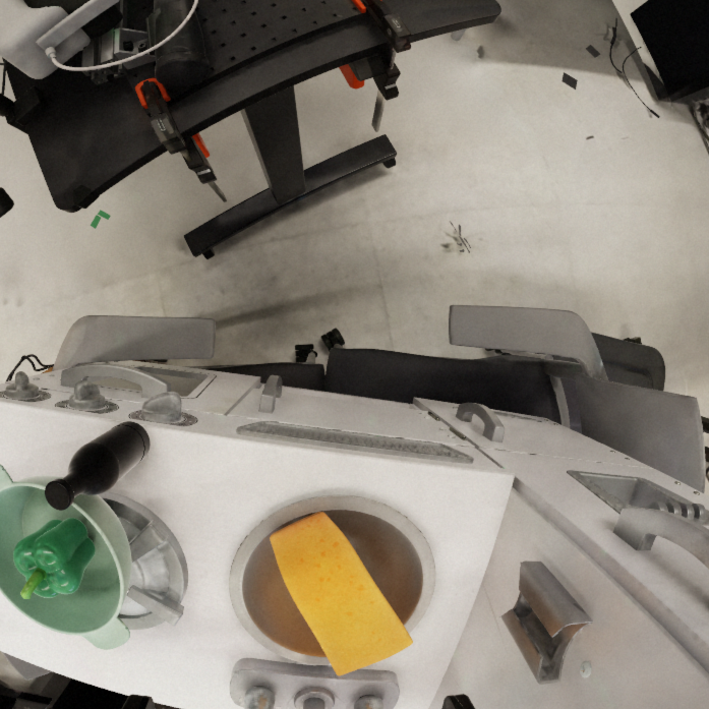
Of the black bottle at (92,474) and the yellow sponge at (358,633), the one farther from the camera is the yellow sponge.
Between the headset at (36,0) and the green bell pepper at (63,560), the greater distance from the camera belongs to the headset.
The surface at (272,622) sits 31 cm from the camera.
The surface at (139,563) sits 27 cm from the camera.
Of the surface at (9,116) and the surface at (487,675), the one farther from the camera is the surface at (9,116).
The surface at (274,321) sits 116 cm from the camera.
